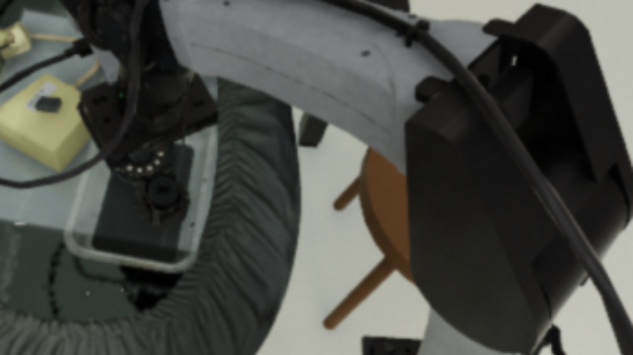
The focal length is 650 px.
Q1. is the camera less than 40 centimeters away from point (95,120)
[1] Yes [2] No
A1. 2

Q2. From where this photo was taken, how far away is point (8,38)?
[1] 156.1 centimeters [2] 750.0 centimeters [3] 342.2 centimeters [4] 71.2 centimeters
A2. 4

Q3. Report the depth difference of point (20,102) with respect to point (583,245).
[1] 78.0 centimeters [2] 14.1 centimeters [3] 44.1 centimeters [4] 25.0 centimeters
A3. 3

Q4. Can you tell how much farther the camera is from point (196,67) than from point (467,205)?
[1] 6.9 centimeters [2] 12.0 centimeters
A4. 2

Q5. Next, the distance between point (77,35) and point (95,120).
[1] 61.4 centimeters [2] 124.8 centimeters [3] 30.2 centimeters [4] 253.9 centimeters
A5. 3

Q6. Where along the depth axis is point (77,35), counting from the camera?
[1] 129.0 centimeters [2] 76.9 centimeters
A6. 2

